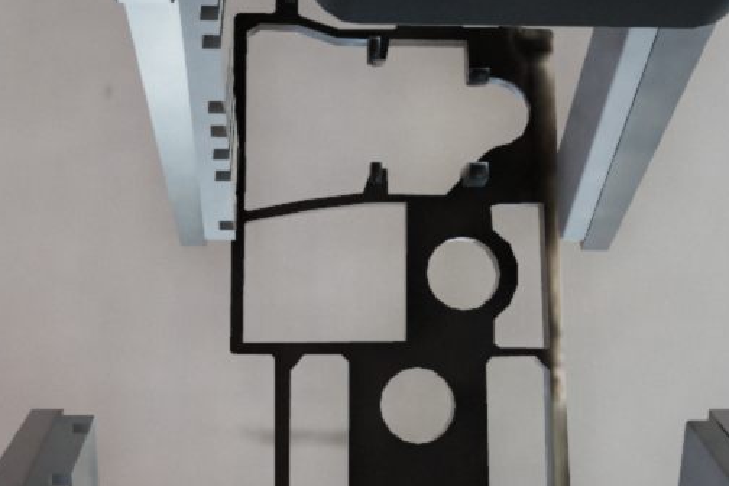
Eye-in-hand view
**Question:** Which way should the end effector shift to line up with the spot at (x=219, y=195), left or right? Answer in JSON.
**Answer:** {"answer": "left"}

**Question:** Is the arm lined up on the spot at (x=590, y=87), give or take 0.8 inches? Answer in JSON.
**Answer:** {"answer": false}

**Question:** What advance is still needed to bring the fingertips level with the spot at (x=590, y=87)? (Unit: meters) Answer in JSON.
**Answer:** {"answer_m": 0.019}

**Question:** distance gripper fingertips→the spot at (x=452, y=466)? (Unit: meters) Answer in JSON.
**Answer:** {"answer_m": 0.022}

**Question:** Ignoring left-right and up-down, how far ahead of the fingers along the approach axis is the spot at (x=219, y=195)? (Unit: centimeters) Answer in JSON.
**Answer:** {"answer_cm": 2.2}

